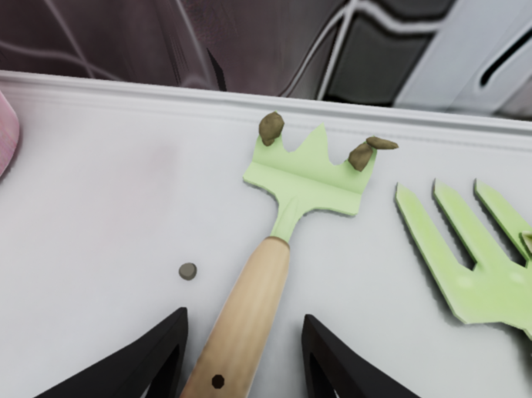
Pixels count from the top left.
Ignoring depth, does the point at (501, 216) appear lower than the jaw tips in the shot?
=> No.
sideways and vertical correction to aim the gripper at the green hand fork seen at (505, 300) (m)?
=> Right by 0.117 metres, up by 0.005 metres.
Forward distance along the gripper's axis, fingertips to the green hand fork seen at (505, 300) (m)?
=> 0.015 metres.
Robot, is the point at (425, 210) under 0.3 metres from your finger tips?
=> Yes.
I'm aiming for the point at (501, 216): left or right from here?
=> Right.
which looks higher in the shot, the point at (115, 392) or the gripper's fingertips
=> The gripper's fingertips.
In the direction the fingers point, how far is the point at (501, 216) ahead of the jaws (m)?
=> 0.057 metres.
